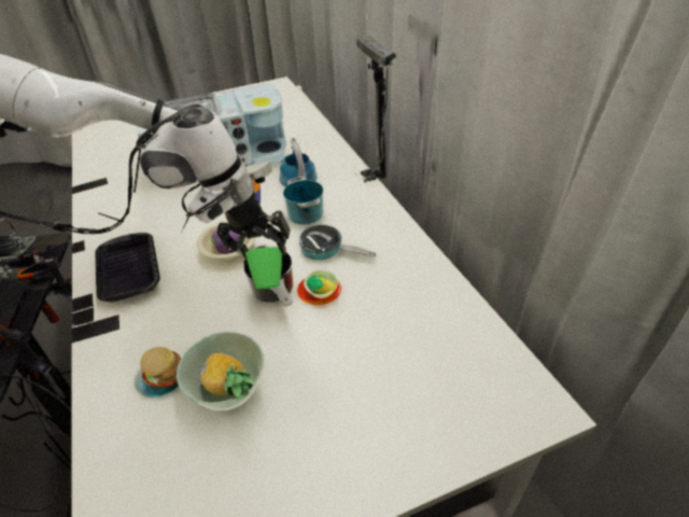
Please report the distance between the lens and the toy hamburger seen at (163, 358). Roughly is fine.
approx. 1.0 m
Distance, the frying pan seen at (351, 249) to the green cup seen at (271, 265)? Roughly is fine.
approx. 0.3 m
Between the surface at (321, 7) and the teal pot seen at (300, 205), which is further from where the shot was taken?
the surface at (321, 7)
From this vantage point, how far off is the black baking tray seen at (120, 278)? Roughly is fine.
approx. 1.3 m
Okay, the frying pan seen at (351, 249) versus the orange pineapple plush seen at (229, 381): which one's closer to the camera?
the orange pineapple plush
The surface at (420, 288) — depth? Roughly is fine.
approx. 1.2 m
Can you tell how far the green cup seen at (271, 265) is from the camera? Roughly is fine.
approx. 1.0 m
Please tell me whether the surface at (506, 112) or the surface at (373, 405) is farther from the camera.
the surface at (506, 112)
